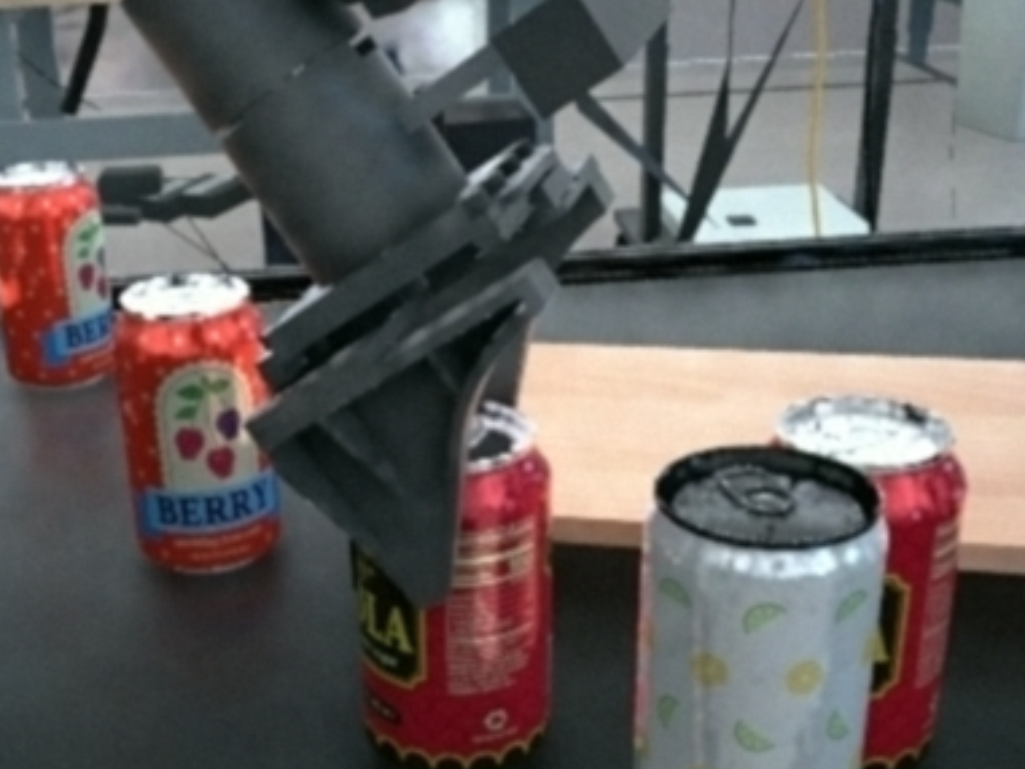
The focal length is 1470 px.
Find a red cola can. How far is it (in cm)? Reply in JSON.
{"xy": [474, 697], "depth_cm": 48.3}
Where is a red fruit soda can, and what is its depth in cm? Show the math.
Pixel: (68, 299)
Opposite edges: (32, 164), (69, 389)
Apparent size = √((69 − 32)² + (389 − 164)²) = 228 px
Physical size ≈ 13.3 cm
Depth = focal length × physical size ÷ apparent size = 1470 × 13.3 ÷ 228 = 85.8 cm
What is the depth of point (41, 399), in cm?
85.2
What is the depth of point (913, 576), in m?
0.452
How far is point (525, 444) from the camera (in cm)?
46.4
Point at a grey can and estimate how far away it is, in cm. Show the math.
Pixel: (770, 660)
Opposite edges: (635, 721), (863, 731)
Apparent size = √((863 − 635)² + (731 − 721)²) = 228 px
Physical size ≈ 5.6 cm
Depth = focal length × physical size ÷ apparent size = 1470 × 5.6 ÷ 228 = 36.1 cm
